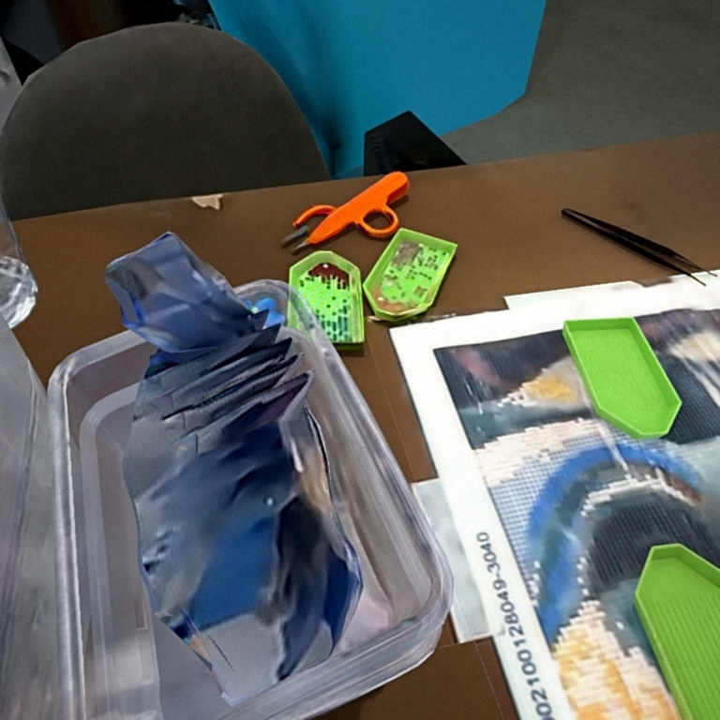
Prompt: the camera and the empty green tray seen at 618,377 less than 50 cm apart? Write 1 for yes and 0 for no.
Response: 1

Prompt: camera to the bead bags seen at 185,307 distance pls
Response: 22.7 cm

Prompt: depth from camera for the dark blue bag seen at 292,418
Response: 23.8 cm

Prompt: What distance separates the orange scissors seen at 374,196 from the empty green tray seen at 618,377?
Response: 22.7 cm

